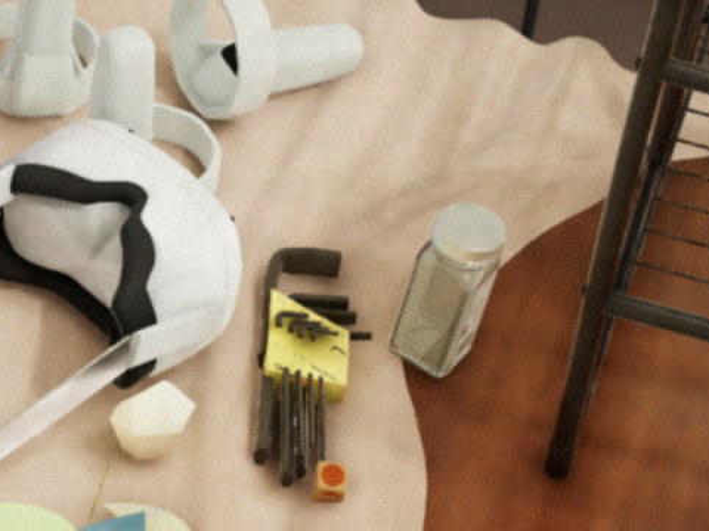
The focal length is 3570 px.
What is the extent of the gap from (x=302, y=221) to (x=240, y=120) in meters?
0.111

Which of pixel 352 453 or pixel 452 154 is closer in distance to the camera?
pixel 352 453

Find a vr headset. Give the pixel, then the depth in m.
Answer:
[77, 242], 2.160 m

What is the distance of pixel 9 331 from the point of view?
2.175 m

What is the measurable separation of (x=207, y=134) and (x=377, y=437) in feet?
0.864

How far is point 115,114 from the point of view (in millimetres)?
2216

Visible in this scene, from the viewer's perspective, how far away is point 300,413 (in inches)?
83.39

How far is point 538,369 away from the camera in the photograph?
87.07 inches

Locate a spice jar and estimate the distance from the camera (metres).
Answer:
(451,306), 2.151 metres

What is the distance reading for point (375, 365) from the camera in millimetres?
2182

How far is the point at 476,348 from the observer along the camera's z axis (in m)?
2.219

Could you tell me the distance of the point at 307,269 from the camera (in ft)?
7.334

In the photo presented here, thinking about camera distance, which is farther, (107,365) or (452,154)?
(452,154)

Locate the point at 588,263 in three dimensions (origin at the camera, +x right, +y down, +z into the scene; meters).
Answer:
(0.150, -0.001, 2.290)

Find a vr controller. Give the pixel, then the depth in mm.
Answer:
[133, 103], 2216 mm

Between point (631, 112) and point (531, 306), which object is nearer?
point (631, 112)

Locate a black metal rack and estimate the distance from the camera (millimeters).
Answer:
(601, 292), 2039 millimeters

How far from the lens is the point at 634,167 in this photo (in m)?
1.976

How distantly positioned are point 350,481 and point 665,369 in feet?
0.780

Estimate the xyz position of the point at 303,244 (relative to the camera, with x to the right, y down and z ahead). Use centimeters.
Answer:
(-3.2, -1.4, 226.0)

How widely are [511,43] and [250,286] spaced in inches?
12.68
